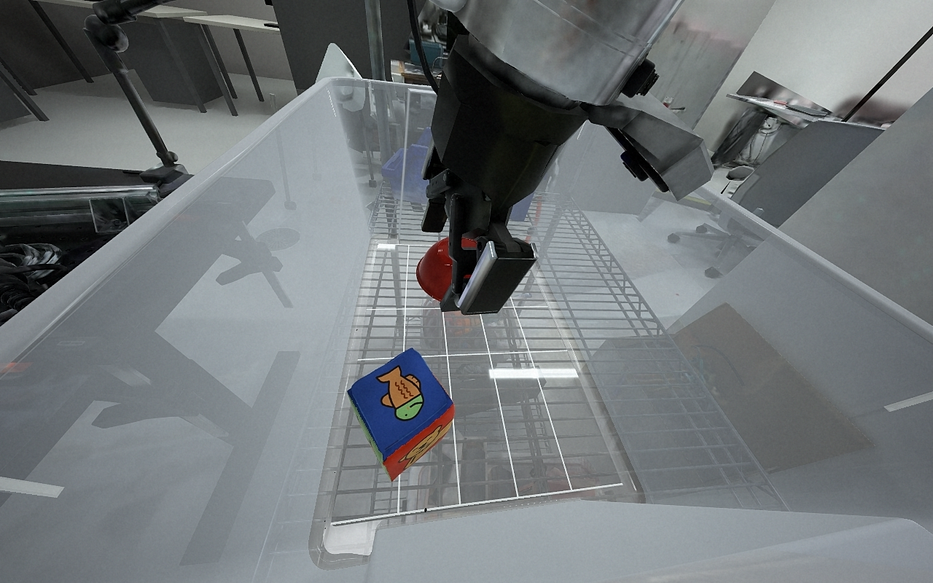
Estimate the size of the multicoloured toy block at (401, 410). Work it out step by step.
True size ≈ 9.7 cm
Endpoints: (376, 369), (427, 450)
Apparent size = √((427 − 376)² + (450 − 369)²) = 96 px
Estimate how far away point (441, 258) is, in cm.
43.6
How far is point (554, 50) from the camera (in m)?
0.093
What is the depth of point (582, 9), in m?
0.085
